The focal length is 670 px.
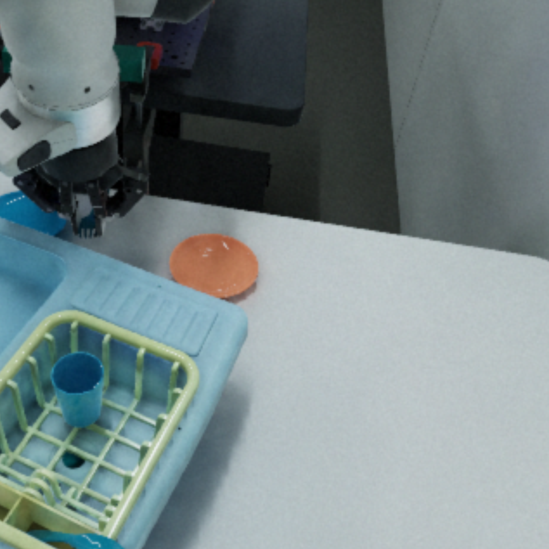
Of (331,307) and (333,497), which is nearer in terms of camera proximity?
(333,497)

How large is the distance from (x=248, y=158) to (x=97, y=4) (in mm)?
1233

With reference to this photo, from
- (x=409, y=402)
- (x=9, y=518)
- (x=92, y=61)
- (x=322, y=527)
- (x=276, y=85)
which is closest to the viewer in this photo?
(x=9, y=518)

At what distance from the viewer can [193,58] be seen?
0.833 meters

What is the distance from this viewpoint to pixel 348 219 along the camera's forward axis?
1.880 meters

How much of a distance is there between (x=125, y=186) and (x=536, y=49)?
0.747 meters

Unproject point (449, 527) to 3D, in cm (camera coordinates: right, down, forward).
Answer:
(14.3, 20.8, 58.8)

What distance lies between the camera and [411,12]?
2.208m

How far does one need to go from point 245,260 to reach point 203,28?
35.1cm

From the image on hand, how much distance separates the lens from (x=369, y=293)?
76.4cm

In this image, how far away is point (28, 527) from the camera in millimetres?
470

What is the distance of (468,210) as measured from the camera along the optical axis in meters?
1.298

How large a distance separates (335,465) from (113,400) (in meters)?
0.203

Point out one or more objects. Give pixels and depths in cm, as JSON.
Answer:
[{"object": "orange plate", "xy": [220, 253], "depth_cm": 76.8}, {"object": "yellow dish rack", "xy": [30, 510], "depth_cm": 45.6}, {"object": "blue utensil", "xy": [109, 546], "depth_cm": 41.9}, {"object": "blue cup", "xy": [83, 381], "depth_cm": 55.2}]

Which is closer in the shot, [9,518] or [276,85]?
[9,518]

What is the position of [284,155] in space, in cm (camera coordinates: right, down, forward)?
(2.9, -36.9, 205.3)

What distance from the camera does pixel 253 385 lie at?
0.655 m

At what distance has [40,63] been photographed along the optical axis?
1.540 ft
